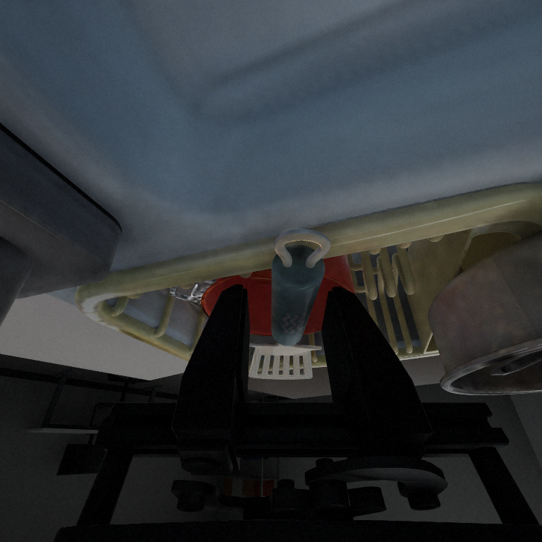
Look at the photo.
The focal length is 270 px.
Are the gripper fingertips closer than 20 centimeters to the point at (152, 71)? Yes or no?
Yes
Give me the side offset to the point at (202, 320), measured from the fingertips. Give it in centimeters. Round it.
Left 5 centimeters
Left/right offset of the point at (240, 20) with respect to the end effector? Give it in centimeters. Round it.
Left 2 centimeters
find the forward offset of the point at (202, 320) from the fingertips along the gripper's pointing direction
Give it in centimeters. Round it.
5 centimeters
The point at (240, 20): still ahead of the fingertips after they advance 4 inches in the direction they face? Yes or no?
No
